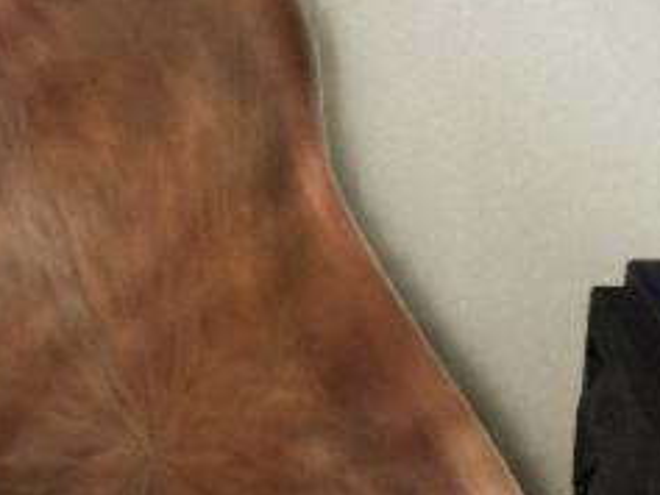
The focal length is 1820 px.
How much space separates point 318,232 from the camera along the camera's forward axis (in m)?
0.162

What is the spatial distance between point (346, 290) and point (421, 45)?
36 mm

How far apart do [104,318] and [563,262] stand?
0.162ft

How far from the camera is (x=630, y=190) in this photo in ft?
0.583

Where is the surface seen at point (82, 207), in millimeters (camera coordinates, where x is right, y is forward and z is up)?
(-21, 153, 3)

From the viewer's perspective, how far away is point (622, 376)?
84mm

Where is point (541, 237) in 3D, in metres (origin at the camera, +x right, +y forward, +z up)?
(0.020, 0.178, 0.001)

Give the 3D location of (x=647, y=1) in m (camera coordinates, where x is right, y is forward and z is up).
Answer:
(0.030, 0.179, 0.024)

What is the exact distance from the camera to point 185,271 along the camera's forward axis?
153 millimetres

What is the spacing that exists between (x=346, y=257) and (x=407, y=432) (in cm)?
1.8

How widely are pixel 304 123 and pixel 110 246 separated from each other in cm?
2.5

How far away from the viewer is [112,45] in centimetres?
16.2

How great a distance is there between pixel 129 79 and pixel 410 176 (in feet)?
0.109

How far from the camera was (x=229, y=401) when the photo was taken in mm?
149

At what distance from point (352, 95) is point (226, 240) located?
0.105ft

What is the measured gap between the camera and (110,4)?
6.42 inches

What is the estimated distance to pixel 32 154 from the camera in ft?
0.511

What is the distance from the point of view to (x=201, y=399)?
0.148 metres
